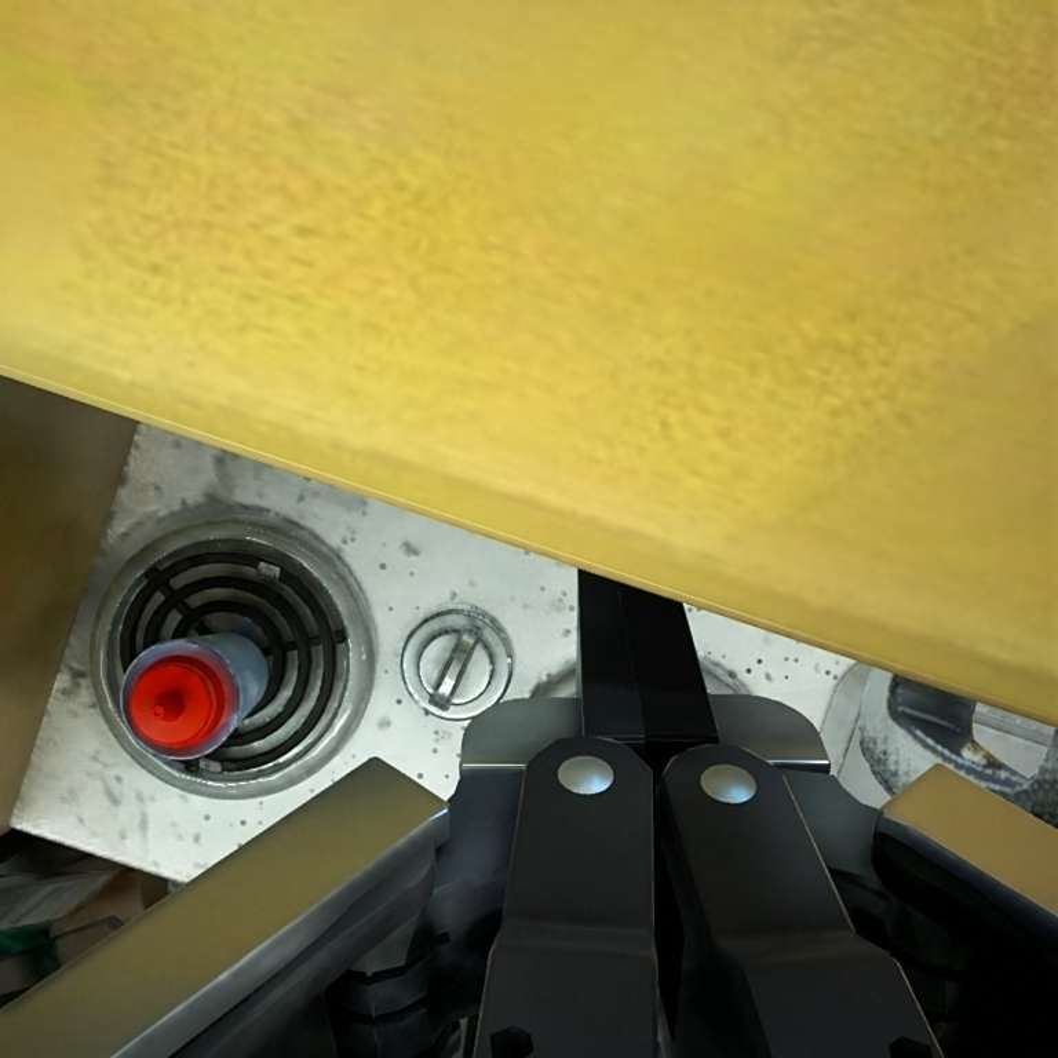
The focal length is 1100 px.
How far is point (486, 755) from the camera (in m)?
0.106
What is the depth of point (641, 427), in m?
0.099
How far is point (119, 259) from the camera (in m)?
0.099
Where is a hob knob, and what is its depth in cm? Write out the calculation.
Location: (459, 667)
Endpoints: (420, 680), (491, 653)
Apparent size = √((491 - 420)² + (680 - 653)²) = 76 px
Physical size ≈ 3.5 cm
Depth = focal length × physical size / apparent size = 1100 × 3.5 / 76 = 50.7 cm
